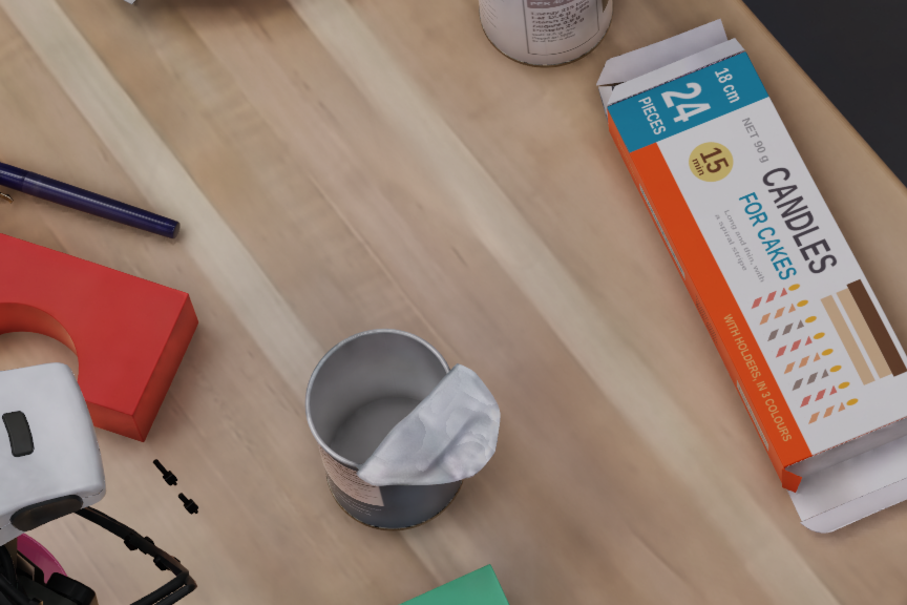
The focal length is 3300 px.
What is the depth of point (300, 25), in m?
1.85
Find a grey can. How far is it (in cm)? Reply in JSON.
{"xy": [420, 453], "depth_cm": 163.0}
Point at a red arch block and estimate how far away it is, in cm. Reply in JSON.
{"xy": [135, 313], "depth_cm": 173.7}
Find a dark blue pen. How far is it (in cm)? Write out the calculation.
Position in the image: (39, 187)
Opposite edges: (24, 181), (178, 232)
Size in pixels = sqrt((178 - 24)**2 + (232 - 181)**2) = 162 px
Real size ~ 9.1 cm
Distance from the camera = focal length * real size / size in pixels = 3300 * 9.1 / 162 = 185.4 cm
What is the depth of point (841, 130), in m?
1.80
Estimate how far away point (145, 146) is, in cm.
182.0
